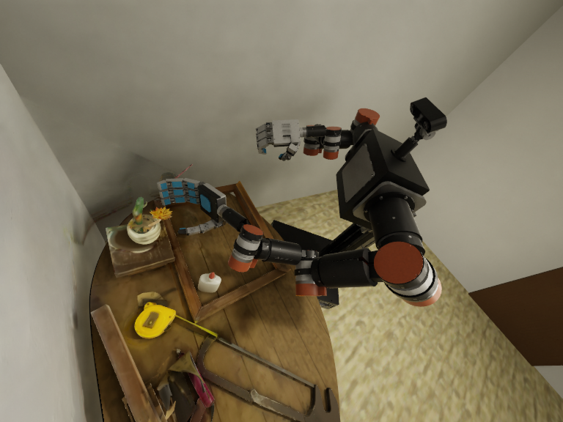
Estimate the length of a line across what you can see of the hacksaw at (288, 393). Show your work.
True span ≈ 50.8 cm
Endpoints: (199, 350), (340, 419)
Span in pixels = √((340 - 199)² + (419 - 350)²) = 157 px
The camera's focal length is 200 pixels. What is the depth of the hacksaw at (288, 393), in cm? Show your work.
Depth = focal length × true span / span in pixels = 200 × 50.8 / 157 = 64.7 cm
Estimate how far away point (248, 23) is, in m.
0.741
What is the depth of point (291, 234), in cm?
158.0
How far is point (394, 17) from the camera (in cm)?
101.7
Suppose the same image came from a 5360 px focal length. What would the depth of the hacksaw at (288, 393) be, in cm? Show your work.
Depth = focal length × true span / span in pixels = 5360 × 50.8 / 157 = 1734.3 cm
